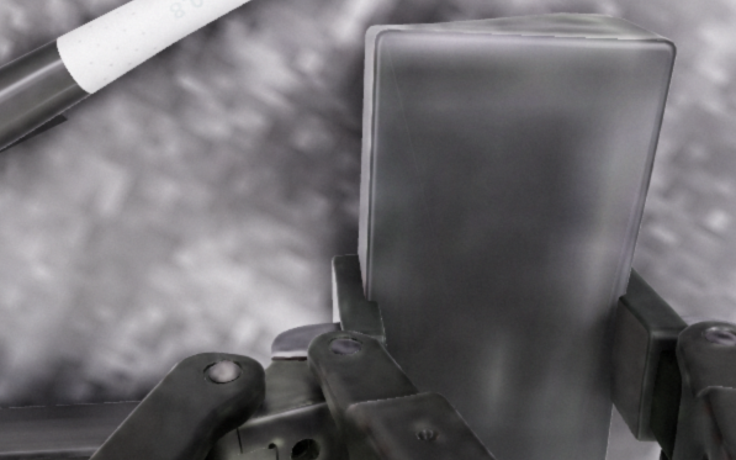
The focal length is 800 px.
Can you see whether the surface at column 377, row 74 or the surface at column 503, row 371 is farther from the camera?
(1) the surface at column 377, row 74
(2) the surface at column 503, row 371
2
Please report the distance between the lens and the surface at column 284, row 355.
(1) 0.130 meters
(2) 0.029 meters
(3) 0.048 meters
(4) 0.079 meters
1
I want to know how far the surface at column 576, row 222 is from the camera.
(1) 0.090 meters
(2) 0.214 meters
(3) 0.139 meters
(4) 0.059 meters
3
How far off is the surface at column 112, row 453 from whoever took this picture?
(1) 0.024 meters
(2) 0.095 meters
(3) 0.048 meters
2
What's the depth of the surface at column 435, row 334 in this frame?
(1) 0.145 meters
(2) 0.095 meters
1
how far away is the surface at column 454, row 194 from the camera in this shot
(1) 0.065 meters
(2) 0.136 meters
2
